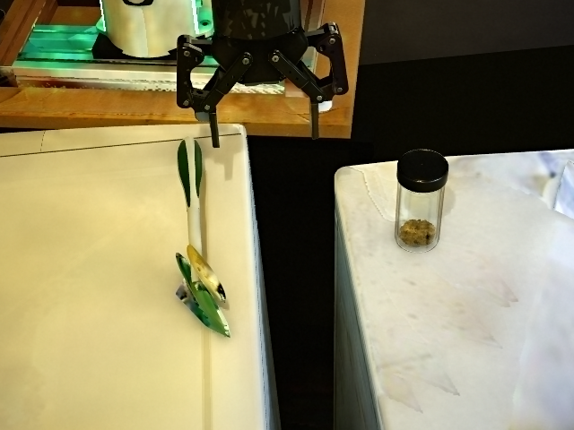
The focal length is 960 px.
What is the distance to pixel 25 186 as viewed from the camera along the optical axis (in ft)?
3.275

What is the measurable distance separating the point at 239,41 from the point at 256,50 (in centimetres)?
1.7

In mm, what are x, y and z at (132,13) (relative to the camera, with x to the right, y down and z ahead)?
(-229, -299, 1427)

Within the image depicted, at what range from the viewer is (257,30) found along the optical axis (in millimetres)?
787

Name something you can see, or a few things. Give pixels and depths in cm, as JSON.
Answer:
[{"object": "scrub brush", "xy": [194, 285], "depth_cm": 85.3}, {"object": "black round cap", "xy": [425, 171], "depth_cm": 94.1}, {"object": "white appliance", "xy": [111, 136], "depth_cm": 104.5}, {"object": "clear cylindrical container", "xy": [412, 230], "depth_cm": 98.2}]

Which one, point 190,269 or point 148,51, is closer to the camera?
point 190,269

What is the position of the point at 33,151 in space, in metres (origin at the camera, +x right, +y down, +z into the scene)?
(-0.273, -0.068, 1.035)

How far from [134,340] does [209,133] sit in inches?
11.13

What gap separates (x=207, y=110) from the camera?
0.852 metres

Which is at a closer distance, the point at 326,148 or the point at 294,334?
the point at 294,334

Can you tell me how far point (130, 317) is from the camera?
2.834 feet

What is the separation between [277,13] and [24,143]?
39.1 centimetres

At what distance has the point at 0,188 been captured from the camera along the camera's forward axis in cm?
99.8

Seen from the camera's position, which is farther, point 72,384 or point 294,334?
point 294,334

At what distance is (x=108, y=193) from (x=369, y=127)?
60.32 inches

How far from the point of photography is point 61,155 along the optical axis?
102.8 centimetres

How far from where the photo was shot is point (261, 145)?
246.3cm

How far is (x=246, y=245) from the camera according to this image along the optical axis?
3.005 feet
